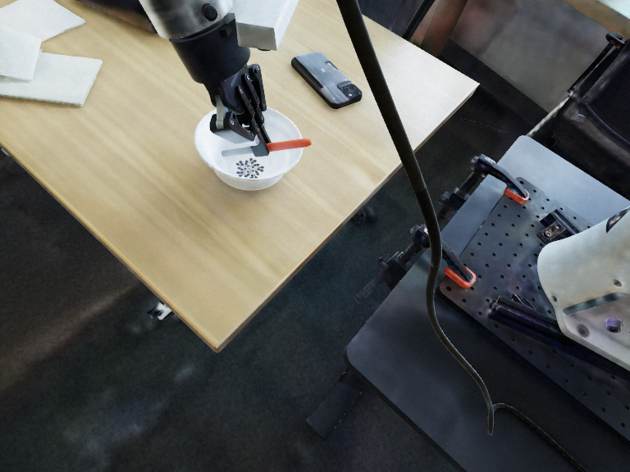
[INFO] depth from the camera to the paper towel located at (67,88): 57 cm
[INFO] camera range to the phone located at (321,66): 70 cm
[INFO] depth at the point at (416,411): 42 cm
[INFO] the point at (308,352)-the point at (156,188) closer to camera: the point at (156,188)
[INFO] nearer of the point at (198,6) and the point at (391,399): the point at (198,6)
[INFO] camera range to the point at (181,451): 97 cm
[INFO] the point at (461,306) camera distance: 49 cm
